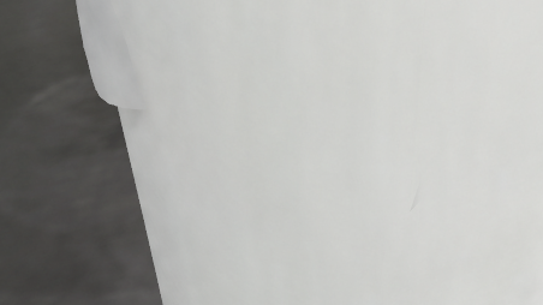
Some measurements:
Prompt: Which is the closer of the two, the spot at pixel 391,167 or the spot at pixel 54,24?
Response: spot at pixel 391,167

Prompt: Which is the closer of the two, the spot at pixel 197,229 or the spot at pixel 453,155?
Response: spot at pixel 453,155

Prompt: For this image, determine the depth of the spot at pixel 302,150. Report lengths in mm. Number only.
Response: 107

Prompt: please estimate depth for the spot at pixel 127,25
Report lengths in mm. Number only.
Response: 109

